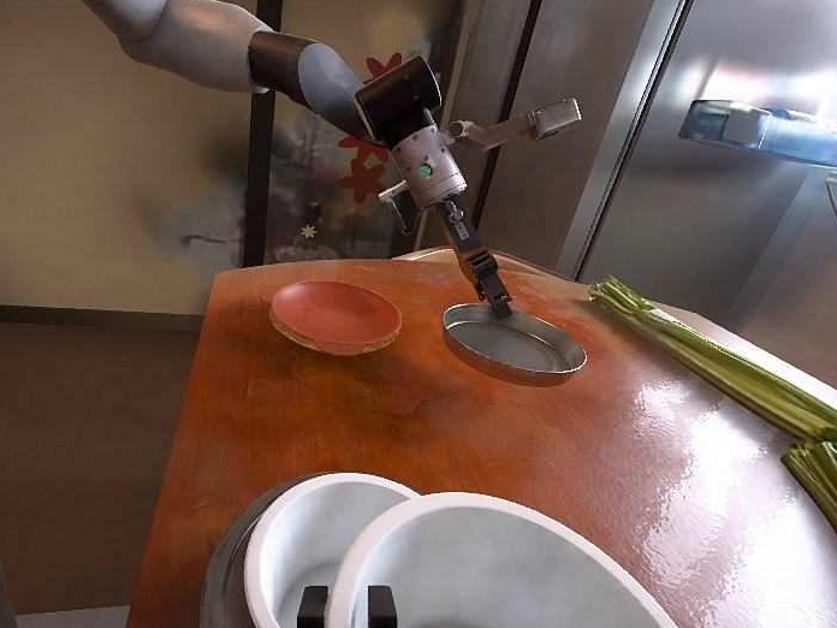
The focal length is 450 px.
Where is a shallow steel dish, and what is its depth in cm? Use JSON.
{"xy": [472, 329], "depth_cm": 49.1}
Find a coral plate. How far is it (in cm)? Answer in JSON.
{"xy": [301, 303], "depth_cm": 57.0}
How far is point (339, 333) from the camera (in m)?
0.529
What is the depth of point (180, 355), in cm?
178.2
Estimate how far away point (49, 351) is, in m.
1.671
